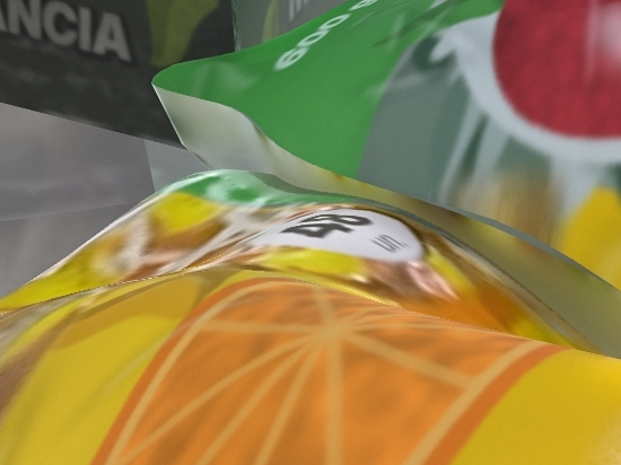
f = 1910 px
Q: Tell me which of the surface at (414, 444) and the surface at (595, 108) is more distant from the lens.
A: The surface at (595, 108)
Q: How much distance lies between the surface at (212, 38) and the surface at (595, 108), point to point, in centimetres?
A: 11.1 centimeters
Q: In terms of distance to the camera, which is greater: the surface at (340, 175) or the surface at (212, 38)?
A: The surface at (212, 38)
Q: closest to cam between the surface at (591, 43) and the surface at (598, 363)?
A: The surface at (598, 363)
Q: depth from camera for the surface at (364, 115)
Report lengths in centimetres.
A: 37.8 centimeters
Q: How far is the surface at (591, 43) from the surface at (414, 444), in centimetres?
A: 14.7 centimeters
